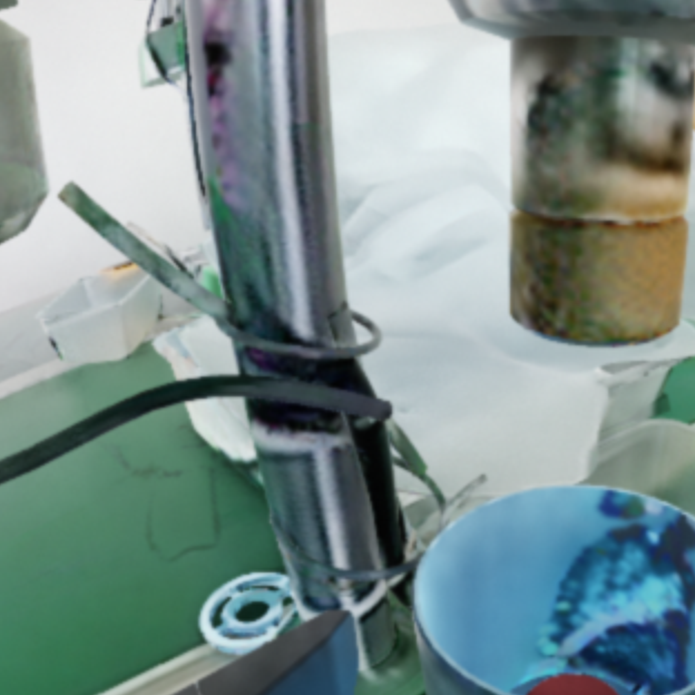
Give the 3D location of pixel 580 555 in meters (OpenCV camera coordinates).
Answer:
(0.042, 0.038, 0.117)

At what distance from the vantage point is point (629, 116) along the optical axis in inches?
2.31

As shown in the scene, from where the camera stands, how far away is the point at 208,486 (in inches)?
17.25

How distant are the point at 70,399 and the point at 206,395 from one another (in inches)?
21.17

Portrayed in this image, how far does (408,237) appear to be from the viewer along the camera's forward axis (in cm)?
50.1

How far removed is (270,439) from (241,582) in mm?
174

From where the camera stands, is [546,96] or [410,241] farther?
[410,241]

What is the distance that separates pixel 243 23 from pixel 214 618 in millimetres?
272

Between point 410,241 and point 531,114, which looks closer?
point 531,114

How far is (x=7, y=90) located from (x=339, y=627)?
0.104m

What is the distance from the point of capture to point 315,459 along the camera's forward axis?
0.581 feet

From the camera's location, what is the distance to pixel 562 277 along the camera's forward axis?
0.066 metres

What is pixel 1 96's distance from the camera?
105mm

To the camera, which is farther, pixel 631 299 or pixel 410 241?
pixel 410 241

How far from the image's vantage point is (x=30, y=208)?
0.380 ft

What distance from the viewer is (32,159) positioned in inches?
4.52

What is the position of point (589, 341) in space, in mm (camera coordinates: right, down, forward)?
(24, -1, 67)

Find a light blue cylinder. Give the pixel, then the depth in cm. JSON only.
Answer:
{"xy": [582, 564], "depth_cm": 11.8}
